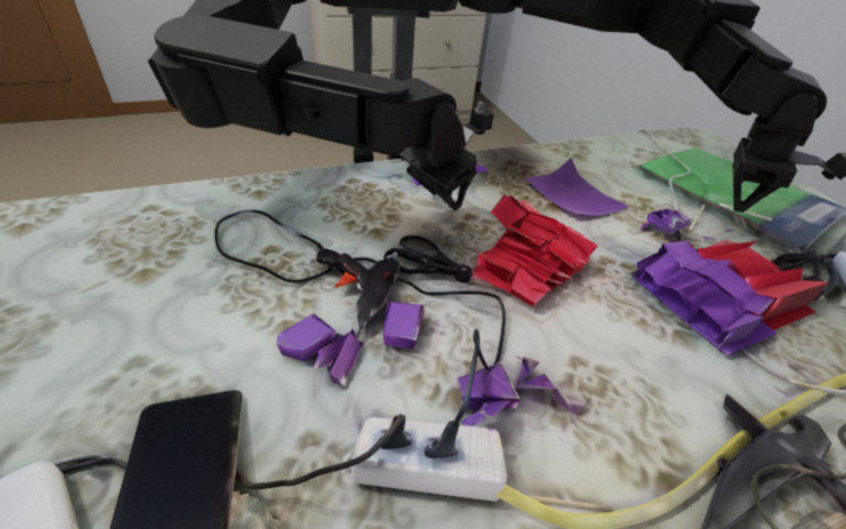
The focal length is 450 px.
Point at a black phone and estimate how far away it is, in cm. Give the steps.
Position in the image: (177, 483)
Edges: (130, 454), (235, 466)
Size in the image = √((235 - 130)² + (466 - 454)²) = 106 px
Actual size ≈ 9.4 cm
Distance from the camera = focal length · actual size / size in the image = 450 · 9.4 / 106 = 39.9 cm
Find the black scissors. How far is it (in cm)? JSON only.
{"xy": [458, 271], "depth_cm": 61.3}
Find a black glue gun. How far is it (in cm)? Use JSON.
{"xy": [373, 284], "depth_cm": 56.8}
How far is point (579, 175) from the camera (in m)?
0.86
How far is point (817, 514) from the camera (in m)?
0.40
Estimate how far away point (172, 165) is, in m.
2.17
